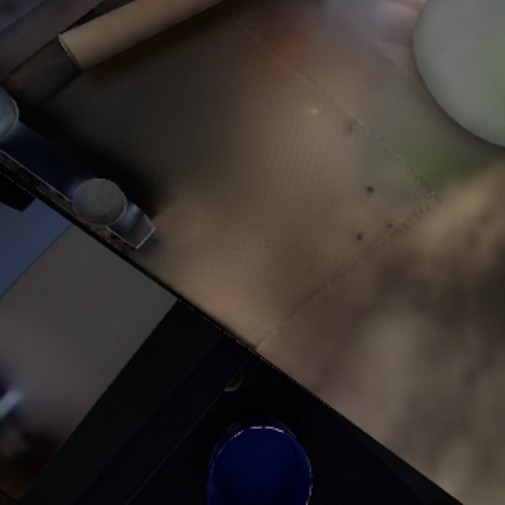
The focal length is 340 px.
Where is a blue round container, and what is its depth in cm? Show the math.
Position in the image: (264, 475)
Endpoints: (207, 476), (311, 476)
Size in the image = 311 − 207 = 104 px
Real size ≈ 12.4 cm
Depth = focal length × real size / size in the image = 340 × 12.4 / 104 = 40.5 cm
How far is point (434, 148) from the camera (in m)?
0.16
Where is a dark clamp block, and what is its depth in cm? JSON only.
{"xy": [19, 145], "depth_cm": 10.6}
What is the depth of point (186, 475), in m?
0.43
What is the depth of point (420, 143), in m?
0.16
